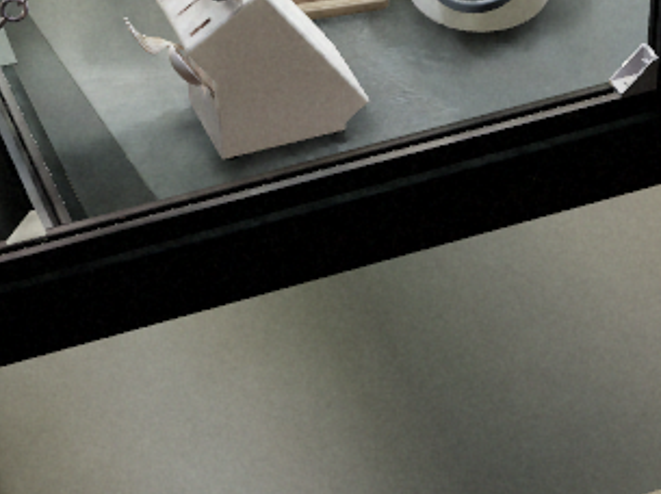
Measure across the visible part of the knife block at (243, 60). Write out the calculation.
True span ~ 10.0 cm
Opposite edges: (188, 97), (307, 18)
Span in the image = sqrt((307 - 188)**2 + (97 - 18)**2) = 143 px
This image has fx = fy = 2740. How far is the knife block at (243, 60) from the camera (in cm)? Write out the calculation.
Distance from the camera = focal length * true span / span in the image = 2740 * 10.0 / 143 = 191.6 cm
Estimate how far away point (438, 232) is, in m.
1.912
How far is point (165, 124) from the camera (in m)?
1.890
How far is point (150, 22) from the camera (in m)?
1.985
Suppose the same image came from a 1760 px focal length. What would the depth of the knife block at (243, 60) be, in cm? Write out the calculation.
Distance from the camera = focal length * true span / span in the image = 1760 * 10.0 / 143 = 123.1 cm
